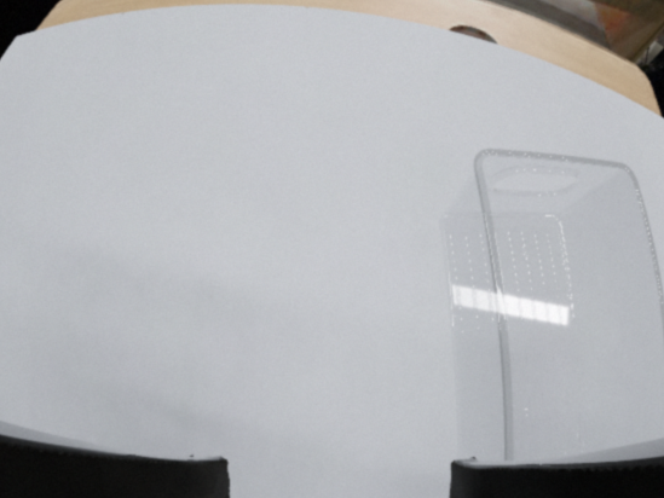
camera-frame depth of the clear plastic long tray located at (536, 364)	18 cm
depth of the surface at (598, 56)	29 cm
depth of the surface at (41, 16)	82 cm
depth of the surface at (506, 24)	29 cm
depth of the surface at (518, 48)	28 cm
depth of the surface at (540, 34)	29 cm
